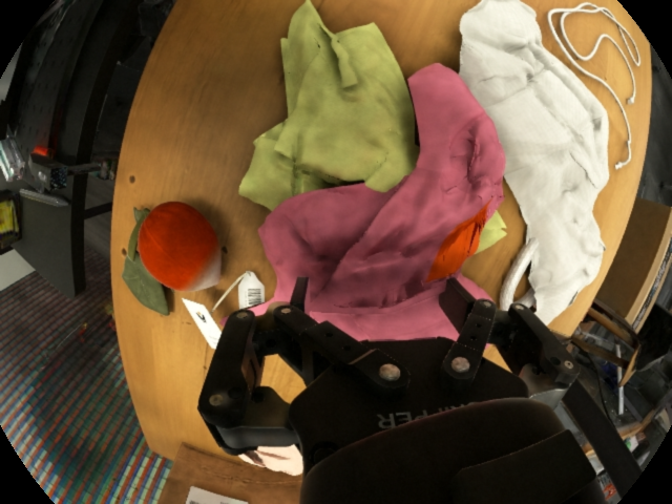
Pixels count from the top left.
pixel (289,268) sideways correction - 5.9 cm left
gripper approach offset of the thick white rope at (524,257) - 2.6 cm
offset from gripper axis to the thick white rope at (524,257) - 14.9 cm right, 0.5 cm up
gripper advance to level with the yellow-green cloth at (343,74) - 0.7 cm
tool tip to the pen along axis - 0.8 cm
